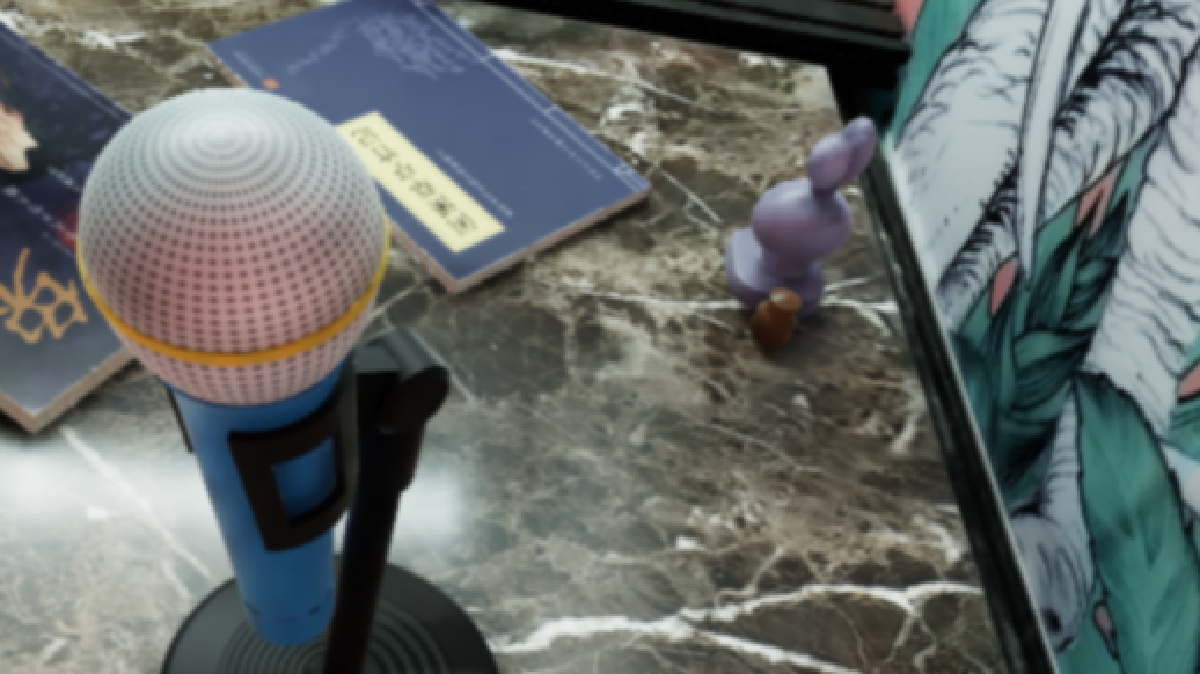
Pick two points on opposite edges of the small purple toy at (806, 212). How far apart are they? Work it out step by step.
Actual span ≈ 4.2 cm
Edges: (763, 194), (849, 231)
Span in the image = √((849 - 763)² + (231 - 194)²) = 94 px
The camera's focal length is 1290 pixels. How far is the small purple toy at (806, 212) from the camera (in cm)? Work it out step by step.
Depth = focal length × actual span / span in the image = 1290 × 4.2 / 94 = 57.6 cm
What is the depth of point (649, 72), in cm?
70.0
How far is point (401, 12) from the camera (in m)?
0.668
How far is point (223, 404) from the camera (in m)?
0.230
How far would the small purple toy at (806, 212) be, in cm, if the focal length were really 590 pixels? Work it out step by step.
Depth = focal length × actual span / span in the image = 590 × 4.2 / 94 = 26.4 cm
